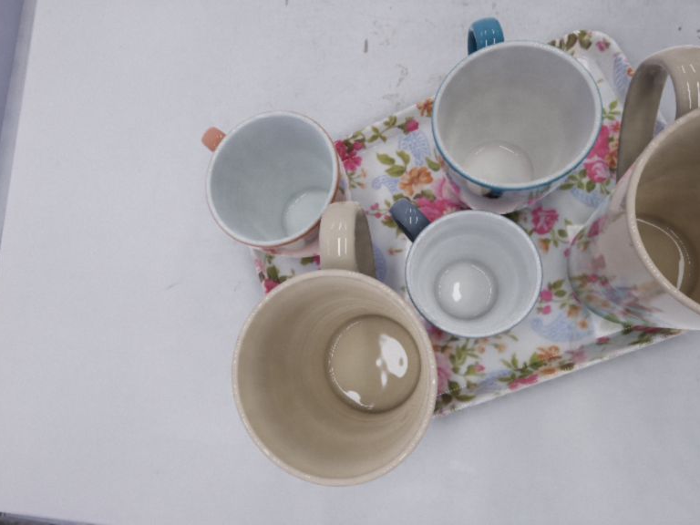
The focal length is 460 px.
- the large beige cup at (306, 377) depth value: 12 inches.
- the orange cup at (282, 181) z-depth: 13 inches.
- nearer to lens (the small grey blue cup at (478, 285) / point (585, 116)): Point (585, 116).
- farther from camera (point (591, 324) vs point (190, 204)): Point (190, 204).
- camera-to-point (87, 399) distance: 15 inches.
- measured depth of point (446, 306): 13 inches.
